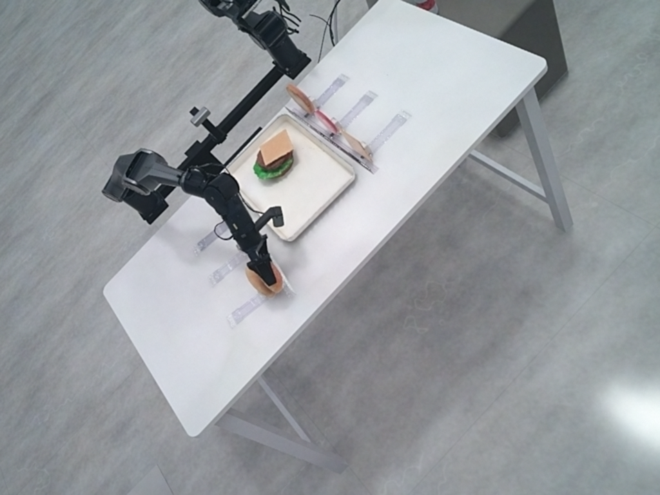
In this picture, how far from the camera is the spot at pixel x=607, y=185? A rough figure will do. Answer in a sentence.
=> Its depth is about 2.0 metres.
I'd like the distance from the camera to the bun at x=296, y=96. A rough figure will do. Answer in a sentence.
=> The camera is 1.6 metres from the bun at x=296, y=96.
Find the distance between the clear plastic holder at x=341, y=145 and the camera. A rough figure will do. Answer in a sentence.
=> It's 1.6 metres away.
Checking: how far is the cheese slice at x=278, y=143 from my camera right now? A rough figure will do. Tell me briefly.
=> Around 1.6 metres.
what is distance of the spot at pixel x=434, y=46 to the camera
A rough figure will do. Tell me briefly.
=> 1.6 metres or so.
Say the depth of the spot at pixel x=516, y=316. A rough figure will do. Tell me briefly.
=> 2.0 metres, roughly.
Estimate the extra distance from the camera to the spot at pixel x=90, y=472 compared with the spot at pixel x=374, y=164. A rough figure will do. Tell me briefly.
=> By about 0.9 metres.
